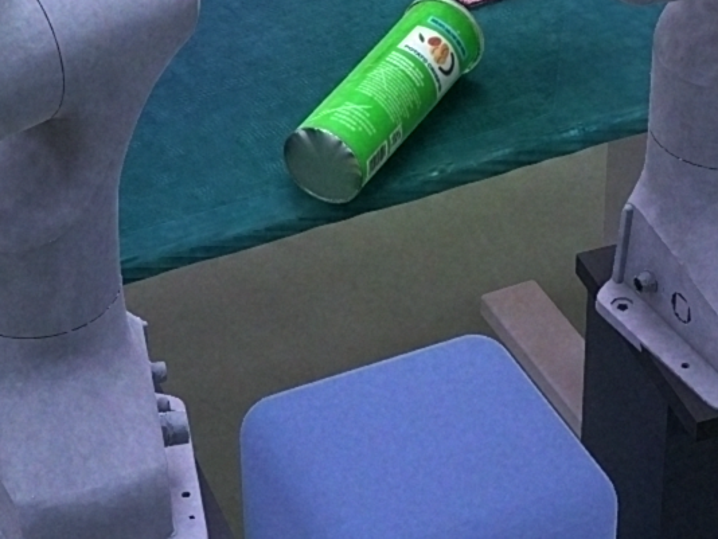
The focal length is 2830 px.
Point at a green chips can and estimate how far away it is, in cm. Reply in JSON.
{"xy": [311, 153], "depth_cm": 214.8}
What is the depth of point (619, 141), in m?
2.80
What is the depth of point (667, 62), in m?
1.93
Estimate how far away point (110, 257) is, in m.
1.80
